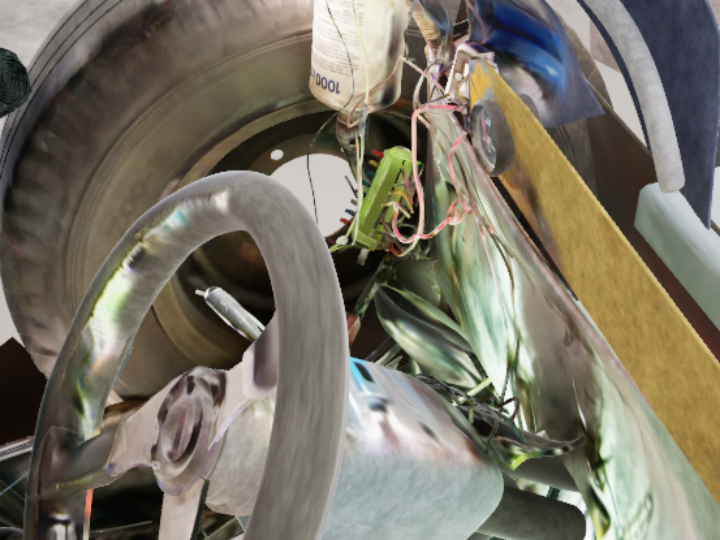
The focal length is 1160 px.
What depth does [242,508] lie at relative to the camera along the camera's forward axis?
74.4 centimetres

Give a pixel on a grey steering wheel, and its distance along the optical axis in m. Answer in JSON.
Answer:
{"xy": [289, 398], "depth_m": 0.608}

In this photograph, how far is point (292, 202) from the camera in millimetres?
688

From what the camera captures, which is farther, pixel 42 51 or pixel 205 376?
pixel 42 51

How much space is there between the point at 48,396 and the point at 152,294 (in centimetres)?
10.6

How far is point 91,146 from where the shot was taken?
1.148 m

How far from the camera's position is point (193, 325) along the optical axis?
4.443ft

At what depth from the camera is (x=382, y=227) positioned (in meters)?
1.054

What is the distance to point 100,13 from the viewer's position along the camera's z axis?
1.152m

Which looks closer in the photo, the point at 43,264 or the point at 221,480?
the point at 221,480

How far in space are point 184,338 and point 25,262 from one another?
0.692ft

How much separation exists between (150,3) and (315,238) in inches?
21.07

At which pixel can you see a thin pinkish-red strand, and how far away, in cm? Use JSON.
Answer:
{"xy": [452, 150], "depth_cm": 91.5}

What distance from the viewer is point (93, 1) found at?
1.179m

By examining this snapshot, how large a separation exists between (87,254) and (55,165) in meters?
0.105

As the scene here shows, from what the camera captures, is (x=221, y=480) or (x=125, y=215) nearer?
(x=221, y=480)

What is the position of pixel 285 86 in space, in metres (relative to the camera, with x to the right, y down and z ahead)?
(-0.075, -0.185, 1.164)

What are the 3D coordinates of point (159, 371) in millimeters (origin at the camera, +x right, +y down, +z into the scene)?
(-235, 119, 1352)

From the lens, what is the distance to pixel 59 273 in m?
1.226
